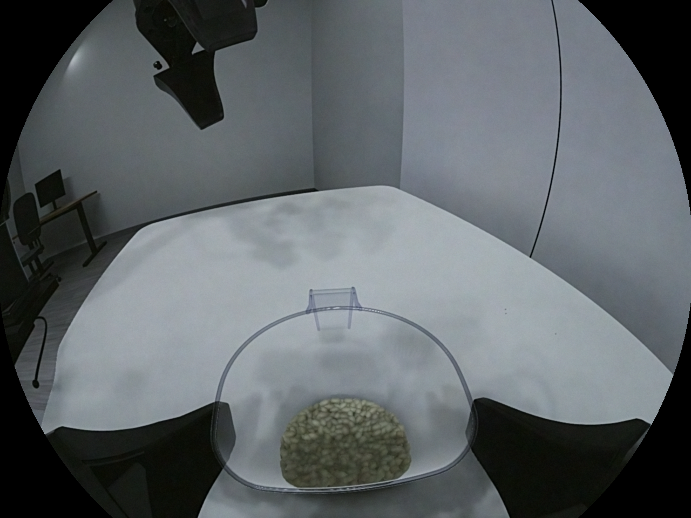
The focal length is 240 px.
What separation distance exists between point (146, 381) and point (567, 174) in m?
0.505

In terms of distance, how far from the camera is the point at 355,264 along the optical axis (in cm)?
25.7

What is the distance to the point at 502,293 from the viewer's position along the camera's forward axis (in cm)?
20.8

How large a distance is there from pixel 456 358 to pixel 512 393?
0.050 metres

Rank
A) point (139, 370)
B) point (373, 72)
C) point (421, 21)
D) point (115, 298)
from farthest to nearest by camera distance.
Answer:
1. point (373, 72)
2. point (421, 21)
3. point (115, 298)
4. point (139, 370)

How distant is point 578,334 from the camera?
0.144 m

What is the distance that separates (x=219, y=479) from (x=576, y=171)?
457mm

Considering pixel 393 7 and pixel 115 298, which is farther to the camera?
pixel 393 7

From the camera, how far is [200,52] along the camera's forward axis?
0.117 m

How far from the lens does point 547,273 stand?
234 mm

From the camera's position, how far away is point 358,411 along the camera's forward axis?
0.339ft

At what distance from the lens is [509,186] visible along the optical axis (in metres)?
0.315

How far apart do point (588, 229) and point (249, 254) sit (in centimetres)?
44.8

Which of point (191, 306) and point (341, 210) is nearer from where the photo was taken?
point (191, 306)

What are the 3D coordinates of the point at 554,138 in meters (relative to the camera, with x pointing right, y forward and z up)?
(0.293, 0.214, 0.169)

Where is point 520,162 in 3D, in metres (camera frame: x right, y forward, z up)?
(0.272, 0.284, 0.150)

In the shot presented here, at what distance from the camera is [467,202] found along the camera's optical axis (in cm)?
41.3
